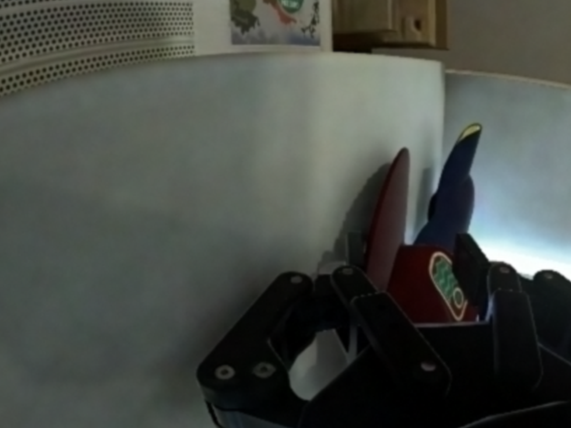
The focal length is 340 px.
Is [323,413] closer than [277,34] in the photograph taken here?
Yes

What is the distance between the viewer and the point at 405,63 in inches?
10.47

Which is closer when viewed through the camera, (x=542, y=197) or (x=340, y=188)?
(x=340, y=188)

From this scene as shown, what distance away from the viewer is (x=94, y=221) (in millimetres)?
67

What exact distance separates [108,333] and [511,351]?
9.8cm

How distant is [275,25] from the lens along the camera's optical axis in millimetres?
372

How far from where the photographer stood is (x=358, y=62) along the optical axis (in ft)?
0.583

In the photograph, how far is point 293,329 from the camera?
120 millimetres

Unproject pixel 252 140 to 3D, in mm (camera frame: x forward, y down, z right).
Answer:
(111, -24, -11)

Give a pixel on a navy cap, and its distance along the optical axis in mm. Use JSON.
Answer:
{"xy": [452, 186], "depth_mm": 372}

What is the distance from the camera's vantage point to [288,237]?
0.141 metres

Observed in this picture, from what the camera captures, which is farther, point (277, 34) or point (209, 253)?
point (277, 34)

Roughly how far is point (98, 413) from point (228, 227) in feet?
0.219

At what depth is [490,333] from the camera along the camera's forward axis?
0.274 feet

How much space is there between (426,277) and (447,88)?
0.443 m

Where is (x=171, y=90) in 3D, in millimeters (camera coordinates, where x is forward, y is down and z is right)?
(80, -31, -29)

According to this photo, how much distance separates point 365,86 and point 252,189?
118 mm

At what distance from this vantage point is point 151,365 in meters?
0.084
